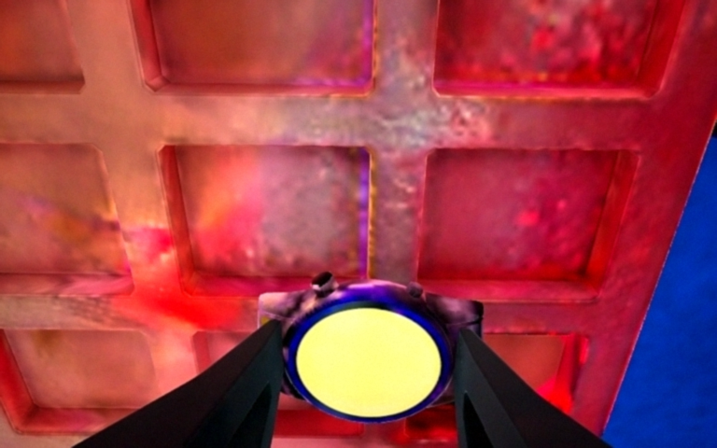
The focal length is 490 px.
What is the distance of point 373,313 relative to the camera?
11.1 cm

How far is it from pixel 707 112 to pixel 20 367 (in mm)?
230

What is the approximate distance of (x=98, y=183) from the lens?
14.4cm

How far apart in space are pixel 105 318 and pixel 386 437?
10.3cm

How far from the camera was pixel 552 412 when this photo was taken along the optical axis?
7.6cm

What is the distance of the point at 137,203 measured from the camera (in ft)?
0.44

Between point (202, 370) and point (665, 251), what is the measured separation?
0.15m

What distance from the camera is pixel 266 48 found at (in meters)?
0.13

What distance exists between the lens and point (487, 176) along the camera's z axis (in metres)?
0.14

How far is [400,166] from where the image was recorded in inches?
5.04

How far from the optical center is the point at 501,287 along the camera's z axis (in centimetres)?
15.4

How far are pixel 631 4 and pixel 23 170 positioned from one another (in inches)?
6.68

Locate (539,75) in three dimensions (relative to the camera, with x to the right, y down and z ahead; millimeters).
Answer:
(47, -39, 129)

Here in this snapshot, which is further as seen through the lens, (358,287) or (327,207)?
(327,207)

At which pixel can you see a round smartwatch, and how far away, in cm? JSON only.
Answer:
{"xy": [407, 355], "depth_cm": 11.6}

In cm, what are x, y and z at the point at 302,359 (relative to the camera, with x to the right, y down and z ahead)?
(-1.4, 3.3, 11.8)

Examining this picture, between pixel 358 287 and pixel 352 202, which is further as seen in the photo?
pixel 352 202
